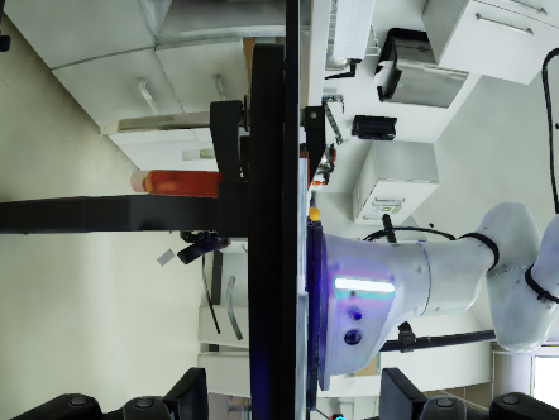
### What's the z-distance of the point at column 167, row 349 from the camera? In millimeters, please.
~1818 mm.

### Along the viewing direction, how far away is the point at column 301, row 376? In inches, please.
~4.1 in.

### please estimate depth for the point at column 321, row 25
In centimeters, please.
~64.7 cm.

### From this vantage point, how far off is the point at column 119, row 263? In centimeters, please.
~133.4 cm.

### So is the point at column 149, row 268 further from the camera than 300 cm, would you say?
Nope.

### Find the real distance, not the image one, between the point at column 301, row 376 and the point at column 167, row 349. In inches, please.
~79.1 in.

